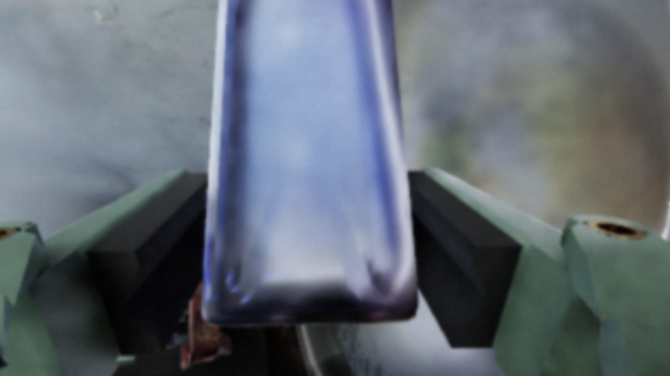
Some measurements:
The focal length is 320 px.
what depth is the spot at pixel (x=258, y=361) at
Spell it out. -> Seven hundred thirty-six millimetres.
Which is the more distant of the spot at pixel (x=362, y=109) and the spot at pixel (x=62, y=254)? -> The spot at pixel (x=362, y=109).
Is the blue rounded block at (x=298, y=174) at less than 60 millimetres from the camera? -> No.
I need to know if the spot at pixel (x=293, y=299) is closer than 100 millimetres to the camera. -> Yes.
What distance separates the spot at pixel (x=258, y=2) from the blue rounded block at (x=298, y=174)? Spell it out. -> Sixty-two millimetres.
How long would a straight line from the spot at pixel (x=62, y=254) to the spot at pixel (x=293, y=299) be? Spell it out. -> Forty-eight millimetres.
Find out if the spot at pixel (x=258, y=2) is farther than 160 millimetres from the camera -> No.
